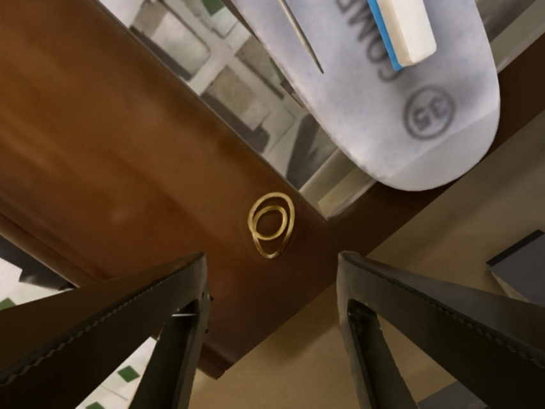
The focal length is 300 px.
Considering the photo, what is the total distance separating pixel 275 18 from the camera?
9.2cm

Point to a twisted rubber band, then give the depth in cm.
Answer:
[252, 227], 11.8 cm

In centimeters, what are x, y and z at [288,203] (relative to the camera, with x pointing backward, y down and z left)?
(-11.6, 0.0, -0.6)

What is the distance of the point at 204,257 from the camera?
7.9 cm

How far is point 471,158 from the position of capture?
0.103 metres

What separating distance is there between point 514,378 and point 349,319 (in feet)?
0.153

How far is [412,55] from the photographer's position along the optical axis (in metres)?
0.079

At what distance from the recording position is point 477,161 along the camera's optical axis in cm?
10.4

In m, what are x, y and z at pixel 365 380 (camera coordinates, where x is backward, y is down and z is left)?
(-0.062, 0.036, -0.019)

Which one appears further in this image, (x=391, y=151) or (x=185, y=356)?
(x=391, y=151)

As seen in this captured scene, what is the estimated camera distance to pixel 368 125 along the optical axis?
10.1cm

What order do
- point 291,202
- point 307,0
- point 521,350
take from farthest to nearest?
1. point 291,202
2. point 307,0
3. point 521,350

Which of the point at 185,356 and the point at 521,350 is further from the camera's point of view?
the point at 185,356

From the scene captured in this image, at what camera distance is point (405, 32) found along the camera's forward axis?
7.7 cm

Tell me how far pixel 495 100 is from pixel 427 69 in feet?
0.081

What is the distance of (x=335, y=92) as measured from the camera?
9.8cm

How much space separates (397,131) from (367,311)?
0.061 m

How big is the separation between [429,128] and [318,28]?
0.159ft
